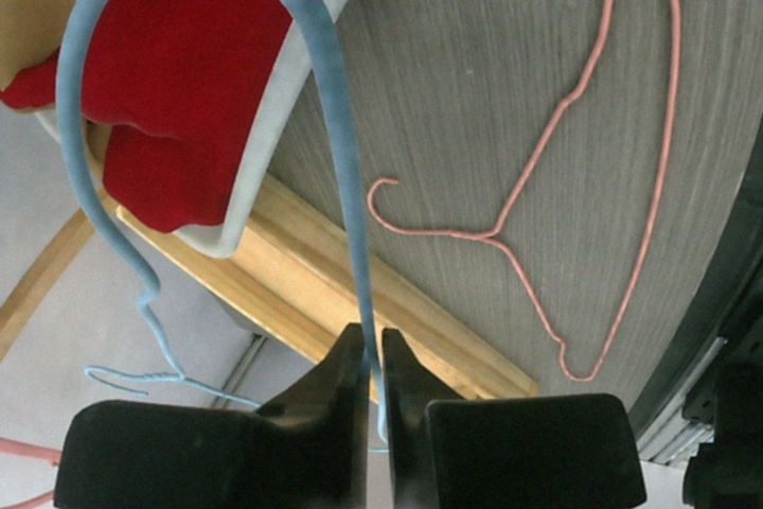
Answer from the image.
<question>How distant is the thin pink hanger at (605, 7) from the gripper fingertips? Measure in cm. Roughly is fine.</question>
<answer>The fingertips are 19 cm from the thin pink hanger at (605, 7).</answer>
<question>Which side would I find the white basket at (243, 199) on relative to my fingers, left or right?</question>
<answer>Should be left.</answer>
<question>would 7 cm of forward travel leave the gripper short of the white basket at (243, 199)
Write 1 for yes and 0 for no.</question>
<answer>1</answer>
